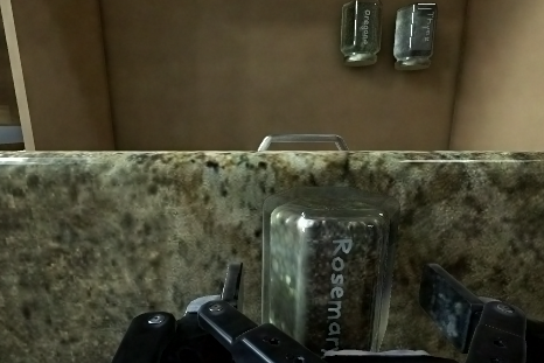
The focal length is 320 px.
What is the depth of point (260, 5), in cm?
54.9
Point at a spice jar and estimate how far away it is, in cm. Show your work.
Location: (368, 14)
Edge pixels: (341, 27), (381, 27)
Span in pixels = 381 - 341 = 40 px
Actual span ≈ 6.3 cm
Distance = focal length * actual span / span in pixels = 320 * 6.3 / 40 = 50.4 cm
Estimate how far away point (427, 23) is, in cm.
50.3
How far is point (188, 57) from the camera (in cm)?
56.7
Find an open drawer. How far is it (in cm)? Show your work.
Location: (294, 139)
Edge pixels: (262, 142), (344, 142)
Span in pixels = 344 - 262 = 82 px
Actual span ≈ 7.2 cm
Distance = focal length * actual span / span in pixels = 320 * 7.2 / 82 = 28.1 cm
